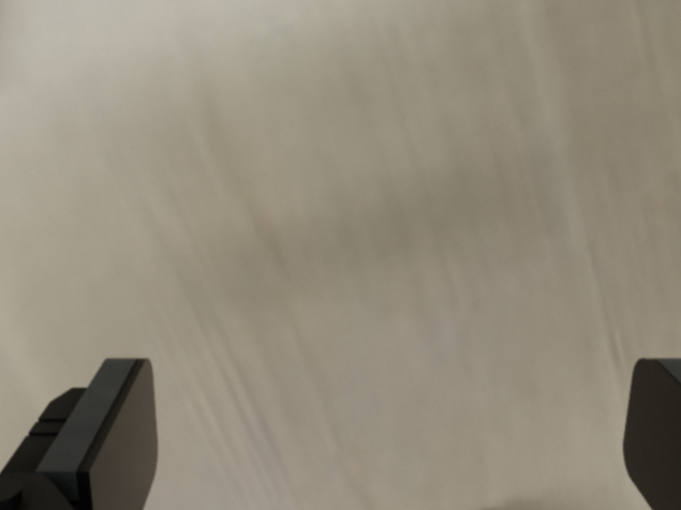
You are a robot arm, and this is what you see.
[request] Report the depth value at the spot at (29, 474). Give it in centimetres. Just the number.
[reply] 9.0
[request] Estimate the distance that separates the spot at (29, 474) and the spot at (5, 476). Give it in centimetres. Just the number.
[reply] 0.3
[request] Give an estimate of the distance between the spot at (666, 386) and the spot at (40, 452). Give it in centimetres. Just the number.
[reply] 9.2
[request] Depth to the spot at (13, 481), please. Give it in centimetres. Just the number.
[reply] 8.6
